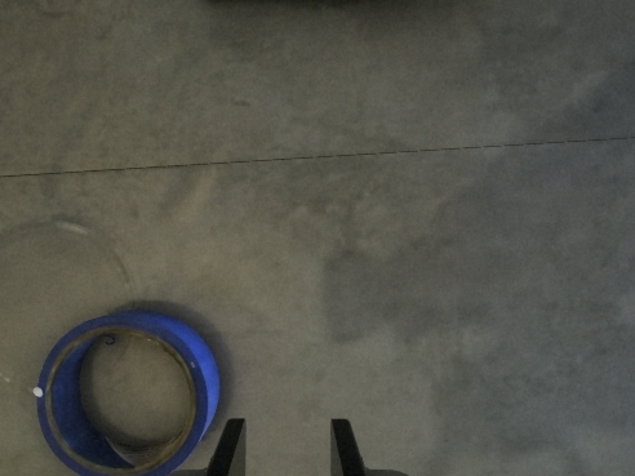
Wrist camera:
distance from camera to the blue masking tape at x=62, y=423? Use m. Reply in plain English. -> About 0.192m.
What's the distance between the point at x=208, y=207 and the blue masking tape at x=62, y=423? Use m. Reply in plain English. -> ~0.145m
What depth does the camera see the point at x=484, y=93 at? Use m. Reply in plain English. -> Approximately 0.229m.
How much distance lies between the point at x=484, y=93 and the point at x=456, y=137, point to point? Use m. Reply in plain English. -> About 0.029m apart.
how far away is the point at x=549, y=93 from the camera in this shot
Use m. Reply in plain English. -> It's 0.230m away.
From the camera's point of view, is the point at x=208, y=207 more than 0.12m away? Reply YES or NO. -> YES
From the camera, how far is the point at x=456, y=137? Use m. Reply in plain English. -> Around 0.227m.
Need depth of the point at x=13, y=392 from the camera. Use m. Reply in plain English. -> The point at x=13, y=392 sits about 0.210m away.
